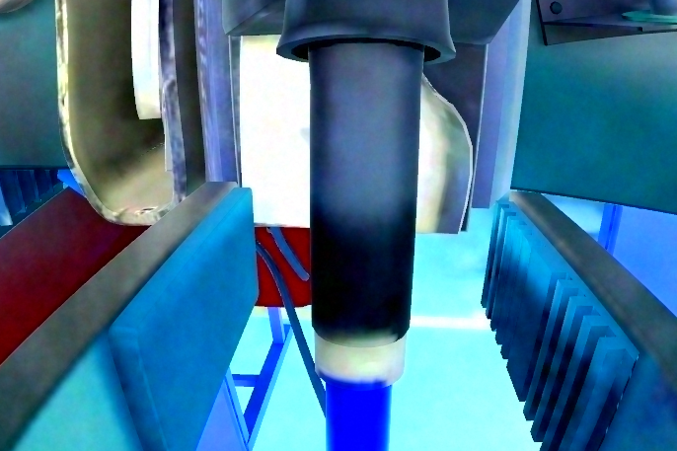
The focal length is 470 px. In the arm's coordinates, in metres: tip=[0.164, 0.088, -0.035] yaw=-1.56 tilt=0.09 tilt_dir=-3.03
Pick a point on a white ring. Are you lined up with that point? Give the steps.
White ring: pixel (145, 10)
Spot straight below the gripper: (371, 221)
Error right in the image: about -0.070 m
Error up in the image: about 0.046 m
Image right, in the arm's axes = (cos(yaw), sin(yaw)) = (cos(-1.56), sin(-1.56)) = (0.011, -1.000)
Image up, in the arm's axes = (-sin(yaw), cos(yaw)) = (1.000, 0.011)
Move = error right * image right + error up * image up = -0.070 * (0.011, -1.000) + 0.046 * (1.000, 0.011) = (0.045, 0.071) m
Goal = tip + move = (0.164, 0.088) + (0.045, 0.071) = (0.209, 0.159) m
Distance to move = sqrt(0.045^2 + 0.071^2) = 0.084 m
Lined up (within 0.02 m)? 0.084 >= 0.02, so no
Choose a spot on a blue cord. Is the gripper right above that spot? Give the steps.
Blue cord: pixel (267, 259)
Spot straight below the gripper: (371, 221)
Error right in the image: about -0.052 m
Error up in the image: about -0.087 m
Image right, in the arm's axes = (cos(yaw), sin(yaw)) = (cos(-1.56), sin(-1.56)) = (0.011, -1.000)
Image up, in the arm's axes = (-sin(yaw), cos(yaw)) = (1.000, 0.011)
Move = error right * image right + error up * image up = -0.052 * (0.011, -1.000) + (-0.087) * (1.000, 0.011) = (-0.088, 0.051) m
Goal = tip + move = (0.164, 0.088) + (-0.088, 0.051) = (0.076, 0.139) m
Distance to move = sqrt((-0.088)^2 + 0.051^2) = 0.102 m
Lined up (within 0.02 m)? 0.102 >= 0.02, so no
